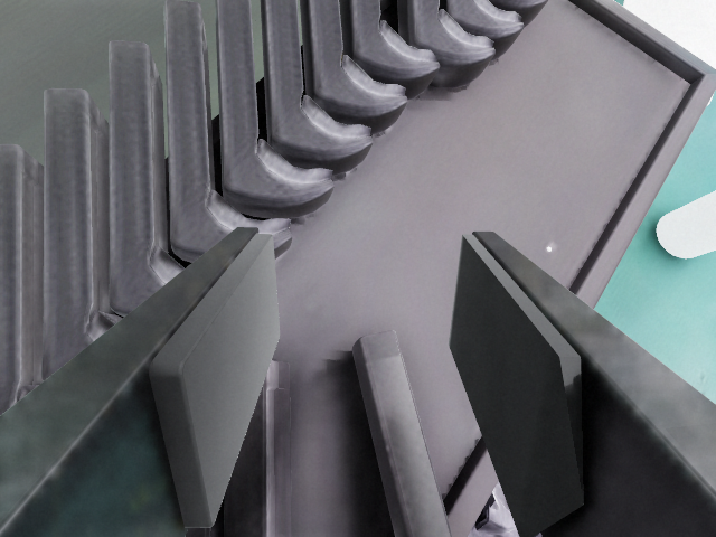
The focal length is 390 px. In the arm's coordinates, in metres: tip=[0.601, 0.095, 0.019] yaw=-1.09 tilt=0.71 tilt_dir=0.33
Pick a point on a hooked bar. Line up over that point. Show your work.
Hooked bar: at (267, 194)
Going straight down, the gripper lands at: (336, 335)
Error right in the image ≈ -0.027 m
Error up in the image ≈ 0.043 m
Image right, in the arm's axes = (cos(yaw), sin(yaw)) = (cos(-1.09), sin(-1.09)) = (0.462, -0.887)
Image up, in the arm's axes = (-sin(yaw), cos(yaw)) = (0.887, 0.462)
Move = error right * image right + error up * image up = -0.027 * (0.462, -0.887) + 0.043 * (0.887, 0.462) = (0.026, 0.044) m
Target = tip + move = (0.601, 0.095) + (0.026, 0.044) = (0.627, 0.139) m
Distance to move = sqrt(0.026^2 + 0.044^2) = 0.051 m
Already lined up (within 0.02 m)? 0.051 >= 0.02, so no
